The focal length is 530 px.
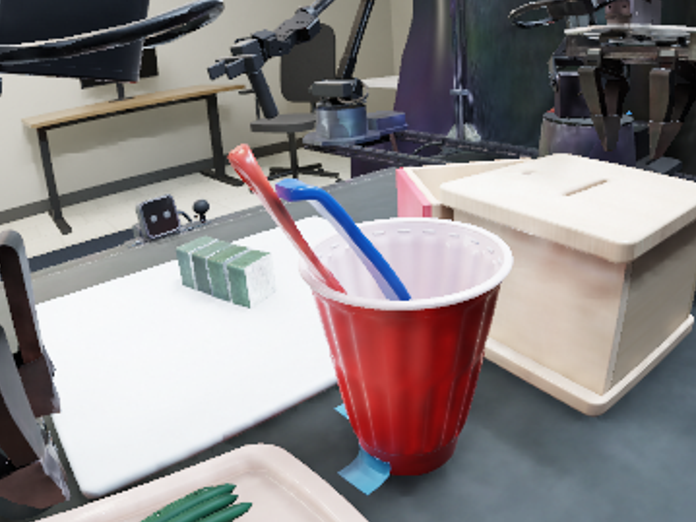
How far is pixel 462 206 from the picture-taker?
33.6 cm

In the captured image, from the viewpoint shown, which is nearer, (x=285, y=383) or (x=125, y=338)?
(x=285, y=383)

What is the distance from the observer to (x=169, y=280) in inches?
19.45

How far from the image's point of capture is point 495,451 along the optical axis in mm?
276

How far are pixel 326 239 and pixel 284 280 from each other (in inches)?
8.68

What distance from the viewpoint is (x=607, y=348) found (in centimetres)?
27.4

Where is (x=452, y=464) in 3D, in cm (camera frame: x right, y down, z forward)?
(5.6, 11.1, 27.1)

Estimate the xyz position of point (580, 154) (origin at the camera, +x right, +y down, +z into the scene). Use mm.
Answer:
(285, -126, 597)

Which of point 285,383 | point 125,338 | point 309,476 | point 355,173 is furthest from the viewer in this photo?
point 355,173

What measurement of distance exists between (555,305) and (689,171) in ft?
1.889

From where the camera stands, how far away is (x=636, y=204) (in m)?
0.289

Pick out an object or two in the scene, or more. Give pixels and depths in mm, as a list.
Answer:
- light wooden box [627, 292]: 261 mm
- blue utensil [373, 259]: 200 mm

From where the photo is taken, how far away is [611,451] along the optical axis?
0.260 metres

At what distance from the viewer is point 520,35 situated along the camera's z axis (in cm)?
81.0

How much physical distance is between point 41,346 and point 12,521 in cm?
12.3

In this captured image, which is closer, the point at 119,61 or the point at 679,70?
the point at 119,61

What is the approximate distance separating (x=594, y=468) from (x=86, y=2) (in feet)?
0.995

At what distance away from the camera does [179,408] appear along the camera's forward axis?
315mm
